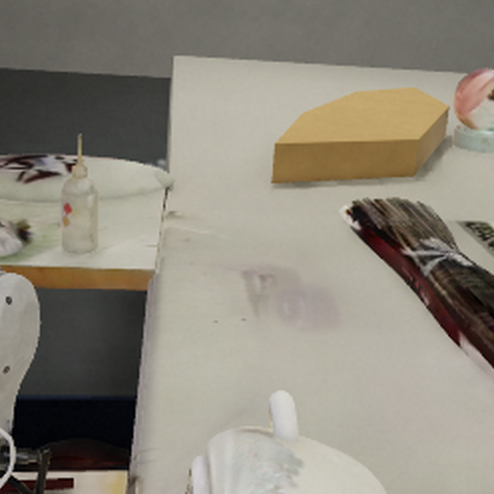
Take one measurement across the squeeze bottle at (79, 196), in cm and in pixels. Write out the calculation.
Physical size ≈ 19.5 cm
Edge pixels: (79, 135), (79, 252)
Apparent size = 252 - 135 = 117 px
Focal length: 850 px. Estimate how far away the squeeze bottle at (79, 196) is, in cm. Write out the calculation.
Distance = focal length · physical size / apparent size = 850 · 19.5 / 117 = 141.7 cm
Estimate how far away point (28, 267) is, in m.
1.351
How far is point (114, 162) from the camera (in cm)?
176.2
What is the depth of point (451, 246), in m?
1.475
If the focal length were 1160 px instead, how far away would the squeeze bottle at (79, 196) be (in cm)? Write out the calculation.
Distance = focal length · physical size / apparent size = 1160 · 19.5 / 117 = 193.3 cm
